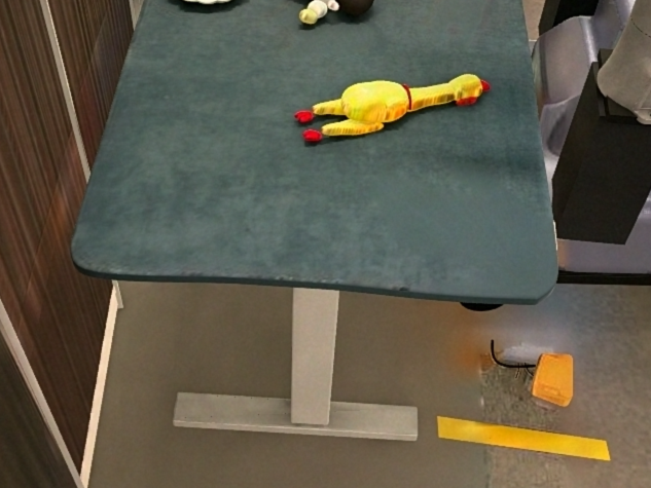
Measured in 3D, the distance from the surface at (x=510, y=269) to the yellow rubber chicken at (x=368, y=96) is 1.2 feet.
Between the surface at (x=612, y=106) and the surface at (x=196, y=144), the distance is 2.3 feet.
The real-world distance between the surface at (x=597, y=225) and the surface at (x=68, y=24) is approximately 3.5 feet.
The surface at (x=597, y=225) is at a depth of 5.8 feet.
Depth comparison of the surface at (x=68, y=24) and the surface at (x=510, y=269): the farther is the surface at (x=68, y=24).
